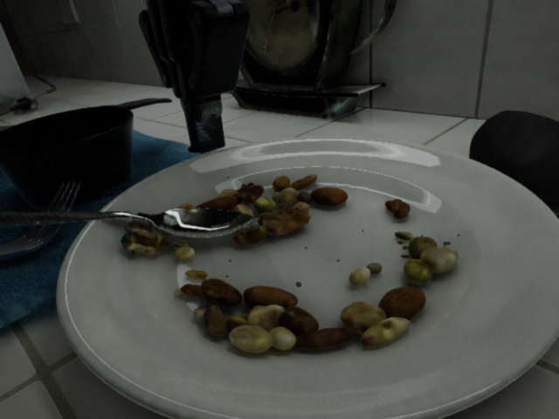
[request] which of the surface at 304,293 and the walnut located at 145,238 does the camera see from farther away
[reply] The walnut located at 145,238 is further away.
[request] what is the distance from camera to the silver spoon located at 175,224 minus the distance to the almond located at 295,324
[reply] Around 6.8 centimetres deeper.
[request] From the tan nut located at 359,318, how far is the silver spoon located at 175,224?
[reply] Best guess: 11.0 centimetres.
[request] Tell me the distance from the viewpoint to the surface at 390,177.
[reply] 22.9 centimetres, roughly.
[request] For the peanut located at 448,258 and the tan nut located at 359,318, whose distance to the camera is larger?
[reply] The peanut is further.
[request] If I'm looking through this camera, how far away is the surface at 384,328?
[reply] Looks like 12.9 centimetres.
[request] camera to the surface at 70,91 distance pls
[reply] Around 81.5 centimetres.
